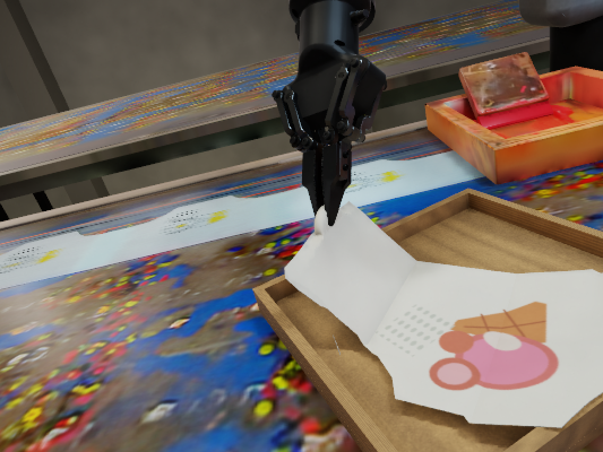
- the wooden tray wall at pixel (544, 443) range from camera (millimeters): 207
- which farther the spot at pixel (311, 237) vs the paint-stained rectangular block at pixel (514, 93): paint-stained rectangular block at pixel (514, 93)
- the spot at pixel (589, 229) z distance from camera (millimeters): 343
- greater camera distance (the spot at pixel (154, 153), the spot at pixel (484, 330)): spot at pixel (154, 153)
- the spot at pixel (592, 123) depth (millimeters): 478
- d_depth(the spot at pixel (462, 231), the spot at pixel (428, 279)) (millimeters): 60
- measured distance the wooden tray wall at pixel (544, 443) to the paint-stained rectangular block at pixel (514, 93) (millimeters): 574
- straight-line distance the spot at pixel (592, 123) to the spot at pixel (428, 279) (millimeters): 285
